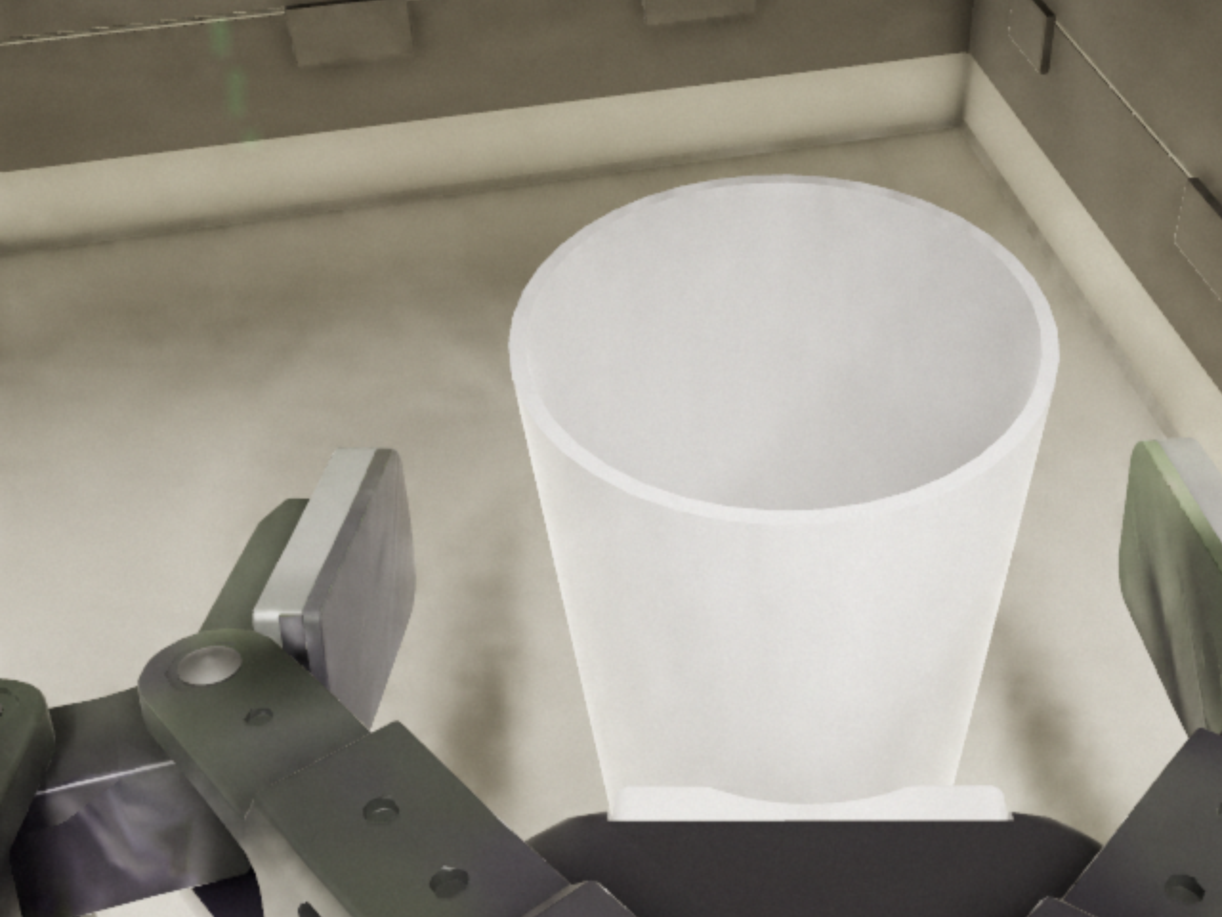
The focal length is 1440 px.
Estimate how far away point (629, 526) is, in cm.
15.7
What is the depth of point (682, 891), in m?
0.10
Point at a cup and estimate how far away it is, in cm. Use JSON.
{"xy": [884, 409], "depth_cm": 21.5}
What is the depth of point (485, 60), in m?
0.38
